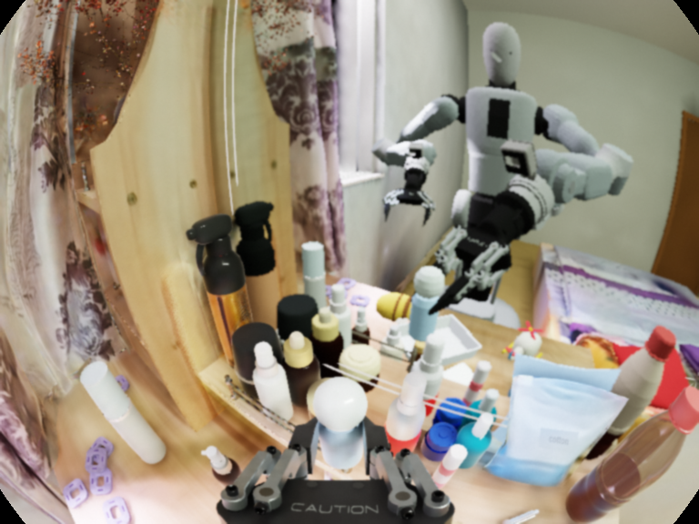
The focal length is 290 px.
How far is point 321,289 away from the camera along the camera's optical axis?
272 mm

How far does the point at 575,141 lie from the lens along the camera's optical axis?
4.78 inches

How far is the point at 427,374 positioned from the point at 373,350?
0.186 feet

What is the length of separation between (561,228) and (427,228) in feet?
0.304

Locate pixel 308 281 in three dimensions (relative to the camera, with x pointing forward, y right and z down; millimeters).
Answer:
(277, -39, 19)

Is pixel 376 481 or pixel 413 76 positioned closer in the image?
pixel 376 481

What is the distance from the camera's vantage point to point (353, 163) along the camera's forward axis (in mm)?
206

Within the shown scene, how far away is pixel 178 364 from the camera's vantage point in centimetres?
30.7

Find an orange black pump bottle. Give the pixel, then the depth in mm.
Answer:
[231,308], 307 mm

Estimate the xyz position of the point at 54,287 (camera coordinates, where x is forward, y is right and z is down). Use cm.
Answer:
(28.0, -46.5, 3.9)

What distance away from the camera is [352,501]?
86 millimetres

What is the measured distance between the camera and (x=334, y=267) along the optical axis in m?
0.254

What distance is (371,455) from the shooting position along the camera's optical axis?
124 mm

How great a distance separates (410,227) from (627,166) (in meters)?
0.158

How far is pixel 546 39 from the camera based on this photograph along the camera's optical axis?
104mm

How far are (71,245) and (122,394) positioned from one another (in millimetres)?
294

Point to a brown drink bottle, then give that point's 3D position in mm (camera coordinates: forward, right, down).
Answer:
[579,488], at (148, 220, 216)

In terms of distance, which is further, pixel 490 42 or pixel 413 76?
pixel 413 76

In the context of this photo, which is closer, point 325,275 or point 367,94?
point 367,94
